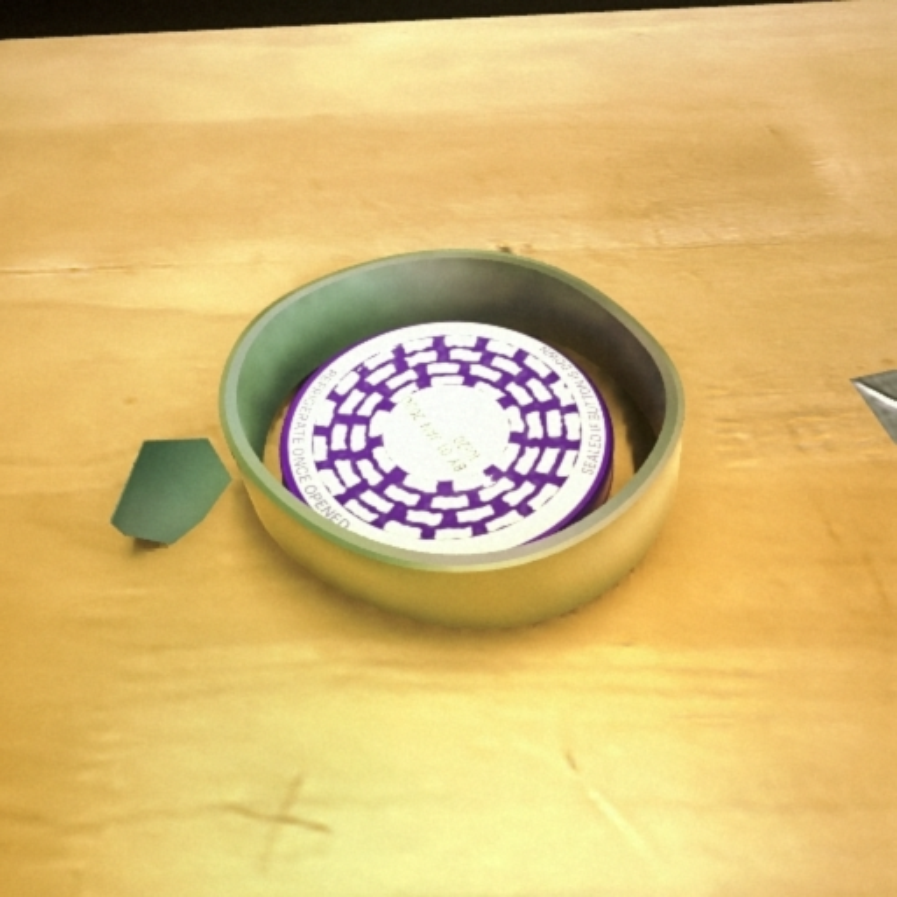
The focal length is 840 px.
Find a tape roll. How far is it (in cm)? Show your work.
Location: (472, 596)
Edge pixels: (226, 438), (681, 438)
Size in the image = 681 - 226 = 455 px
Real size ≈ 7.6 cm
Depth = focal length · real size / size in the image = 840 · 7.6 / 455 = 14.0 cm
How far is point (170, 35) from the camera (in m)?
0.314
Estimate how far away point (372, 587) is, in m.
0.139
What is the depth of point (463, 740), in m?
0.133
